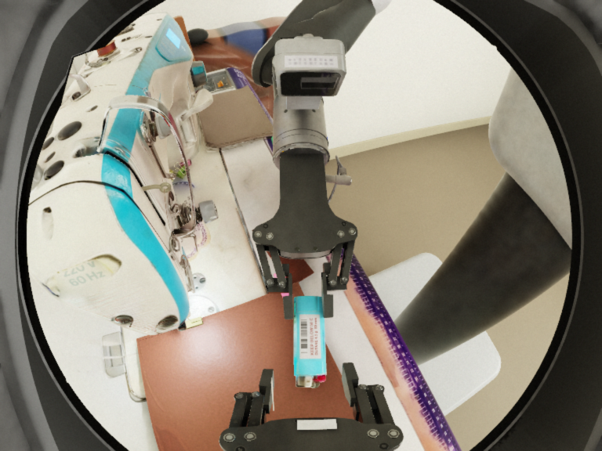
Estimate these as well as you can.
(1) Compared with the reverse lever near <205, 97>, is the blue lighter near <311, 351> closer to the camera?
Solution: Yes.
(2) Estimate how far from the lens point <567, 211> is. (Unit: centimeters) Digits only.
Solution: 14.5
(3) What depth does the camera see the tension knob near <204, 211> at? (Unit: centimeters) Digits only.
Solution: 20.5
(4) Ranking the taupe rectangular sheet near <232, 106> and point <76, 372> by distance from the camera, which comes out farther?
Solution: taupe rectangular sheet near <232, 106>
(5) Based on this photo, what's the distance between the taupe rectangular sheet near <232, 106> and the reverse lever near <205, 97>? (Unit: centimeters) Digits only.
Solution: 14.8
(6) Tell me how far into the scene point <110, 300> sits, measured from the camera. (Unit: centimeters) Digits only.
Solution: 14.0
